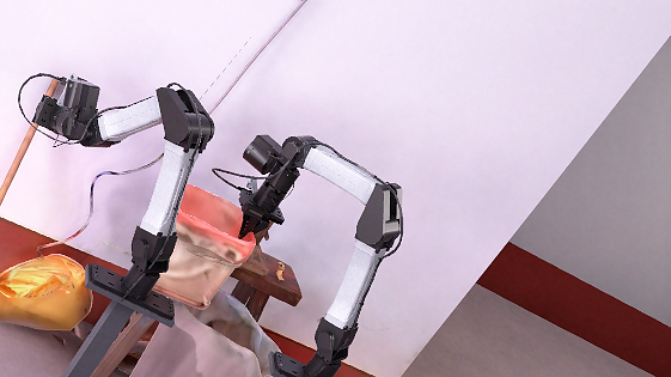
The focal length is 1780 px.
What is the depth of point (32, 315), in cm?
421.3
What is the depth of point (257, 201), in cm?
391.3
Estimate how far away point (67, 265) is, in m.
4.300
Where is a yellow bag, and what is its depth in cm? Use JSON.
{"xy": [25, 293], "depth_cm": 419.5}
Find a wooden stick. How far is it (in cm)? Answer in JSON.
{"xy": [32, 131], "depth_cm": 408.6}
